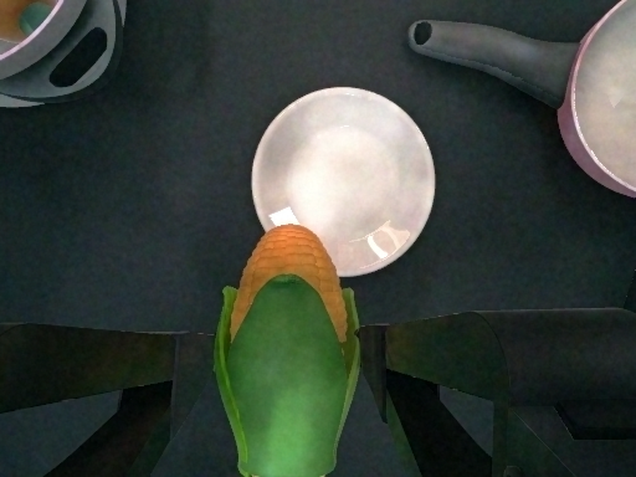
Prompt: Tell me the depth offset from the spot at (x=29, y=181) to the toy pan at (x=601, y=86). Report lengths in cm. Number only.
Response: 3.4

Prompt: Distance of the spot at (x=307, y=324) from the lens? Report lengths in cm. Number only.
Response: 9.9

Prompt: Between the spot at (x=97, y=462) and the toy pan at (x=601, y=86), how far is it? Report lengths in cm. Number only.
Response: 28.8

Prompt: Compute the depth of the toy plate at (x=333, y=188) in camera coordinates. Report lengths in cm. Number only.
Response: 20.2

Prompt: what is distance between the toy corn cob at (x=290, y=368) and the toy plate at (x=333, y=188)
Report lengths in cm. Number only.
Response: 12.3

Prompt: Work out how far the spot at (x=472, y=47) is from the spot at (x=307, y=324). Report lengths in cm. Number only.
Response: 17.3

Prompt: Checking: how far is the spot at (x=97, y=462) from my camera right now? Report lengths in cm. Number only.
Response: 7.5

